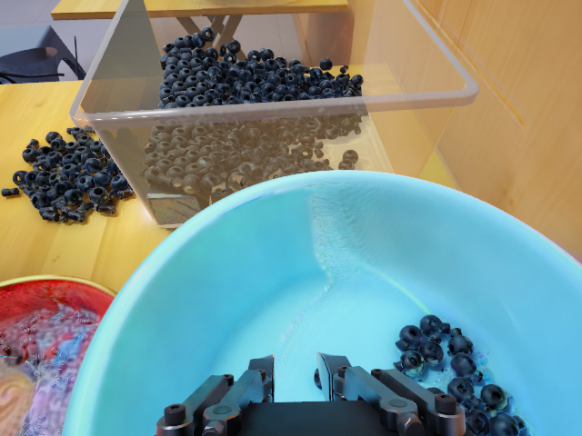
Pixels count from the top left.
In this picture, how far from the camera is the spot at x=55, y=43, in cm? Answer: 120 cm
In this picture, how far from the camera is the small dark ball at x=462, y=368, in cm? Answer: 27 cm
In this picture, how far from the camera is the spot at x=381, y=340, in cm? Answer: 31 cm
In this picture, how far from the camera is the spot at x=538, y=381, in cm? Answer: 25 cm
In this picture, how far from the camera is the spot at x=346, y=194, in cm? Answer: 30 cm
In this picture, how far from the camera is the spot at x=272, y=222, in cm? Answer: 30 cm
